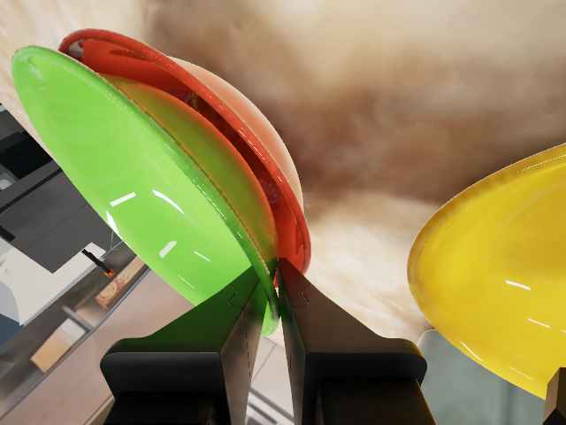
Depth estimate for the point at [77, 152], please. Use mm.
170 mm
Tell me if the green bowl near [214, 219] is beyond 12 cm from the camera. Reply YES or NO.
YES
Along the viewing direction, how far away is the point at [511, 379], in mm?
129 mm
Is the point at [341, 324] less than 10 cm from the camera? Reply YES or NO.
YES
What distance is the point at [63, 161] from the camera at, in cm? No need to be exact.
17 cm
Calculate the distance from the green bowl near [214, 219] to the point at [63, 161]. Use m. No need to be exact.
0.10 m
